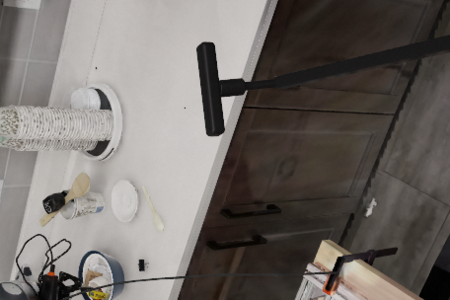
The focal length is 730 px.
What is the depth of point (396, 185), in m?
2.393
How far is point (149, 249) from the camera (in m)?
2.056
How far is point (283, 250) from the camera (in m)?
2.287
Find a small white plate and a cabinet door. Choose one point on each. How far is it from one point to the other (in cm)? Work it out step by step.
Small white plate: at (120, 207), depth: about 212.9 cm
Cabinet door: at (264, 187), depth: about 205.2 cm
Offset in the image plane: about 41.1 cm
Depth offset = 212.9 - 205.2 = 7.7 cm
Straight-line distance = sqrt(offset in the image plane^2 + depth offset^2) = sqrt(41.1^2 + 7.7^2) = 41.8 cm
